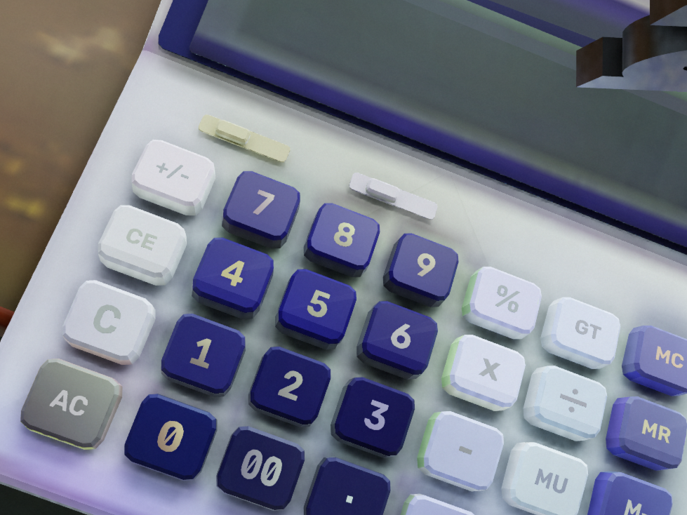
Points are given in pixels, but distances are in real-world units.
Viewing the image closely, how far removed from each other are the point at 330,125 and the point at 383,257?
0.035 m

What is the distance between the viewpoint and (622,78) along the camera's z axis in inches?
2.40

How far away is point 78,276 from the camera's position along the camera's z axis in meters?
0.151

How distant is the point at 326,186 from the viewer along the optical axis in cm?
16.4

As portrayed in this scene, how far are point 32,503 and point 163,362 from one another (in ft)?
2.984

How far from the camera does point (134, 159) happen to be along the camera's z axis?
0.159 metres

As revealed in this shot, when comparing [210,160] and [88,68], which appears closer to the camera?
[210,160]

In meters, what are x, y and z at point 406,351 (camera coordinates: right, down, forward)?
(0.014, 0.021, 0.151)

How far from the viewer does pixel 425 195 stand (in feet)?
0.549

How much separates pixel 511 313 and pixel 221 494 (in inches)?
2.97

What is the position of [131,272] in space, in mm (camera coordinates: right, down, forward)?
(-46, 3, 149)

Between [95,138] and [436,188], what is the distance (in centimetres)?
8.9

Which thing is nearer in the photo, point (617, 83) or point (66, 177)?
point (617, 83)

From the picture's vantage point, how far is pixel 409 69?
0.167 m

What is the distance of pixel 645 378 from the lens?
0.524 feet

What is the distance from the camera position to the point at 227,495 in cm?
14.5

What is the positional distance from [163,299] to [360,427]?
5.1cm

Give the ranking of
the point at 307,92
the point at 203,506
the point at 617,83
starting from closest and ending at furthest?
1. the point at 617,83
2. the point at 203,506
3. the point at 307,92

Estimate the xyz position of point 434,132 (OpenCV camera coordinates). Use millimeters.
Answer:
(22, -31, 167)

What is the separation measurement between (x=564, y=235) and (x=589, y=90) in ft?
0.121

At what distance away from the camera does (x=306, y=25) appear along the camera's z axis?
16.6 cm

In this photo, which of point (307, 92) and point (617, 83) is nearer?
point (617, 83)

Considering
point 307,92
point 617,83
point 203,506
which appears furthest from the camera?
point 307,92
